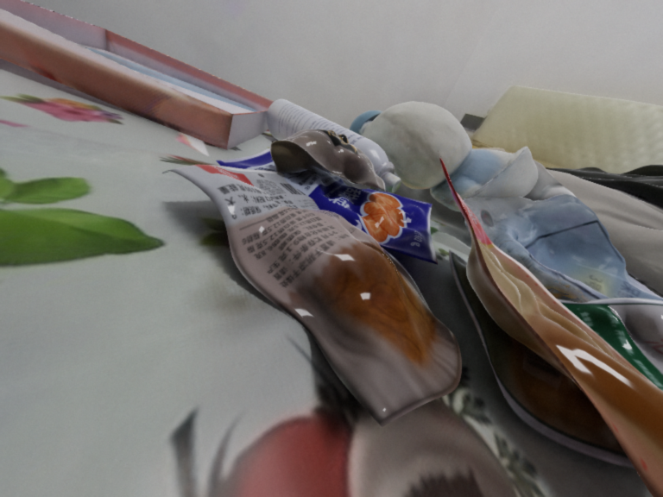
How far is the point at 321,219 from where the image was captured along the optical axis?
0.10m

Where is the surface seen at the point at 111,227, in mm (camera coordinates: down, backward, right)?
(-9, -83, -94)

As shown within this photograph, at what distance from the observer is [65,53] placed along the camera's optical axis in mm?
157

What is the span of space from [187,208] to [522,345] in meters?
0.18

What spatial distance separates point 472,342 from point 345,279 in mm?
83

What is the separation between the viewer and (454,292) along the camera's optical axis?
13.4 cm

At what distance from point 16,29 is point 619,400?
15.89 inches

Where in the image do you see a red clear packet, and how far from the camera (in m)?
(586, 355), 0.067 m

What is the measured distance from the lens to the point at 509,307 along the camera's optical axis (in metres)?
0.07

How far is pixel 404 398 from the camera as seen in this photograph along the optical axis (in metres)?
0.05

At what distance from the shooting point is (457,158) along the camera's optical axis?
0.680 feet

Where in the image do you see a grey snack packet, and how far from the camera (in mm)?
(306, 157), 139 mm

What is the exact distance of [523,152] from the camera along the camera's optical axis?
0.19 meters

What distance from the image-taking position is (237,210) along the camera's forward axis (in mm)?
79

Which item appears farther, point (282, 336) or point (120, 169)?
point (120, 169)

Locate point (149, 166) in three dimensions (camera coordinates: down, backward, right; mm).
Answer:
(-55, -131, -122)

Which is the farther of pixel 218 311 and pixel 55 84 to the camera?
pixel 55 84

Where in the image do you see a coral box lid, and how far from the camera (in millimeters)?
[46, 45], 154 millimeters

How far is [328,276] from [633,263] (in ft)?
1.22

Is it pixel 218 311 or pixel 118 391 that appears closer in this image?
pixel 118 391
